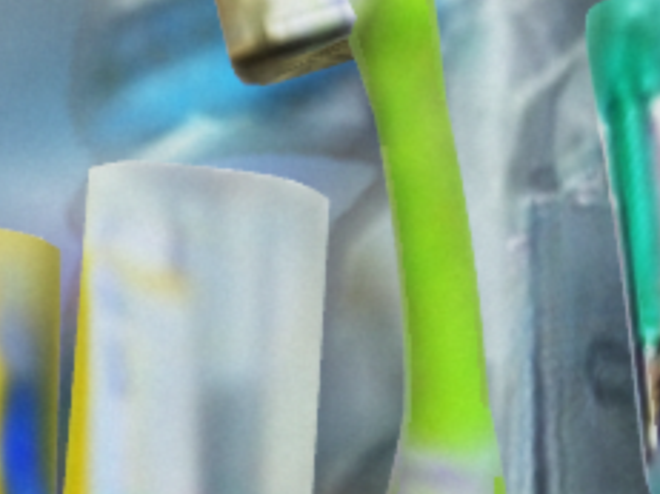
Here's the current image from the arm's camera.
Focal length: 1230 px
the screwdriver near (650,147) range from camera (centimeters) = 16
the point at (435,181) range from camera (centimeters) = 11
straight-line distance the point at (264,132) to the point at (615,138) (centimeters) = 5
